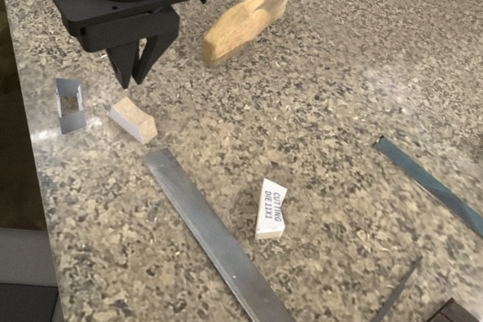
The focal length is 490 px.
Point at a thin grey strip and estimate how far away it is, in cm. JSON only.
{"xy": [398, 289], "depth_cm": 38.9}
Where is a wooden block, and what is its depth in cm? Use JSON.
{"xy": [253, 15], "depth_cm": 53.3}
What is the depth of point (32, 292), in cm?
100.0
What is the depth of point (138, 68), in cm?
39.6
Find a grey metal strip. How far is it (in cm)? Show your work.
Location: (215, 245)
Endpoints: (202, 250), (229, 230)
Size in the image = √((229 - 202)² + (250 - 230)²) = 34 px
Actual size ≈ 2.8 cm
Depth = focal length · actual size / size in the image = 490 · 2.8 / 34 = 40.4 cm
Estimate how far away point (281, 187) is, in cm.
42.0
